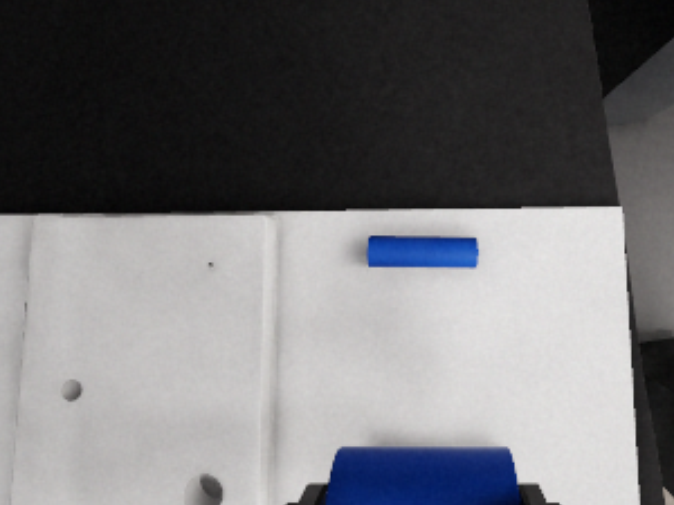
the blue thin cylinder located at <412, 245> z distance from camera - 19.1 centimetres
depth at point <657, 79> - 41.6 centimetres
point <423, 63> depth from viewpoint - 20.7 centimetres
